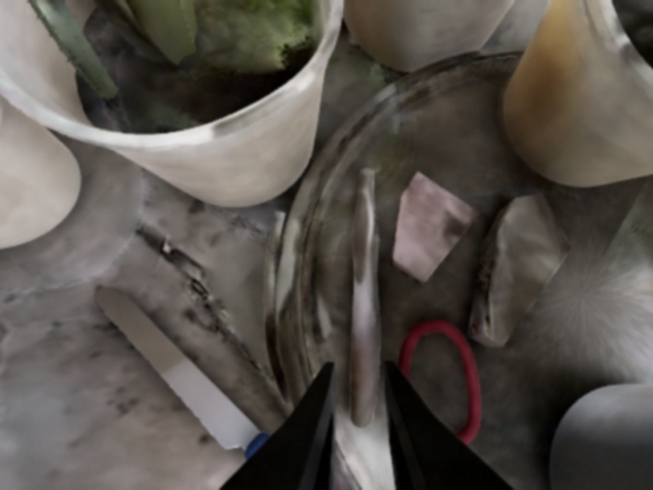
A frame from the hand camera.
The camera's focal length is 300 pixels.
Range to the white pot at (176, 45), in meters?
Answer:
0.117
